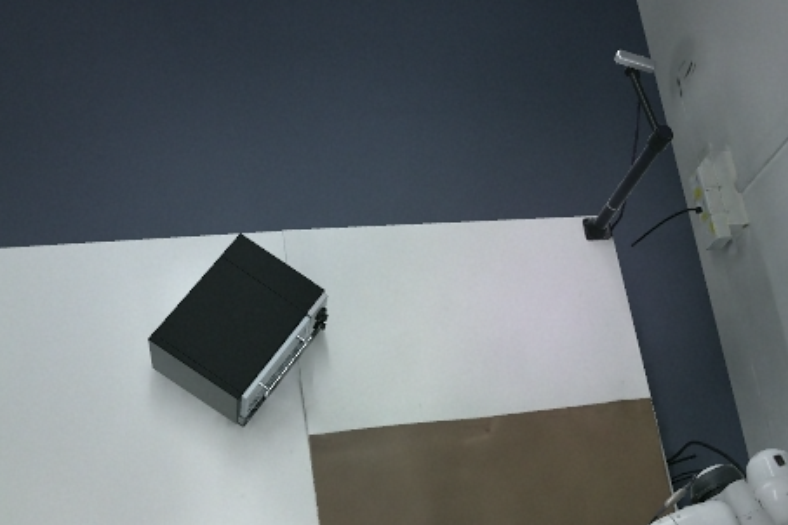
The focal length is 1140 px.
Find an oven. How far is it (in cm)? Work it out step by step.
Position in the image: (230, 329)
Endpoints: (187, 392), (290, 267)
Size in the image = sqrt((290 - 187)^2 + (392 - 267)^2) = 162 px
True size ≈ 33.1 cm
Depth = focal length * true size / size in the image = 1140 * 33.1 / 162 = 232.9 cm
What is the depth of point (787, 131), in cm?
315.6
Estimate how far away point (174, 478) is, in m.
2.327
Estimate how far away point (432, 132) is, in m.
3.666
